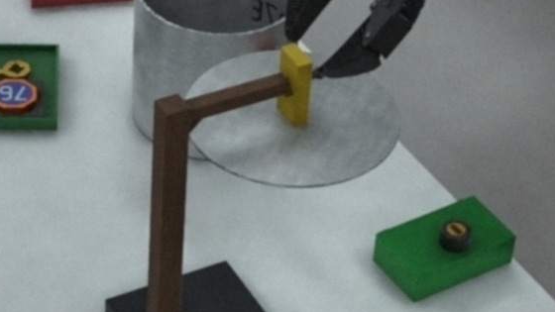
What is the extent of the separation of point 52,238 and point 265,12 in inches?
12.86

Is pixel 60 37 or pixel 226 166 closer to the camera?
pixel 226 166

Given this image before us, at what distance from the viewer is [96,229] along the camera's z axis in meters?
2.004

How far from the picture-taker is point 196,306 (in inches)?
75.05

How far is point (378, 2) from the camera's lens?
5.643 feet

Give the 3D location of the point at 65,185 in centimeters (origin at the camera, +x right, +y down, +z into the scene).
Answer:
(-19.8, 2.8, 204.8)

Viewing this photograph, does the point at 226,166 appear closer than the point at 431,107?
Yes

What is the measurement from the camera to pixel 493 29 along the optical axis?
355.0 cm

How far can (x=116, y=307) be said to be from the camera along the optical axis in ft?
6.231

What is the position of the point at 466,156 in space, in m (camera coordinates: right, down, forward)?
(0.286, 0.001, 3.294)

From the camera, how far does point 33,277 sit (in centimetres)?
195.0

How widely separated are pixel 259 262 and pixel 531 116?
57.67 inches

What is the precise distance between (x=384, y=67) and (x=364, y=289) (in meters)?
1.512

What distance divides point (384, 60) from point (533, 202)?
0.390 meters

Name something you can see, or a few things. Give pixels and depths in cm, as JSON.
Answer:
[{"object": "orange octagonal disc", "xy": [19, 103], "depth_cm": 210.2}, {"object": "green box", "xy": [409, 247], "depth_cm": 196.1}, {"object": "green tray", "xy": [43, 60], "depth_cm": 217.9}]

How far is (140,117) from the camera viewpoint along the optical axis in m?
2.103

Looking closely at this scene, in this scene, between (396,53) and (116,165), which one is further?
(396,53)

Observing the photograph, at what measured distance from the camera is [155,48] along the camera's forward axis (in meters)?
2.029
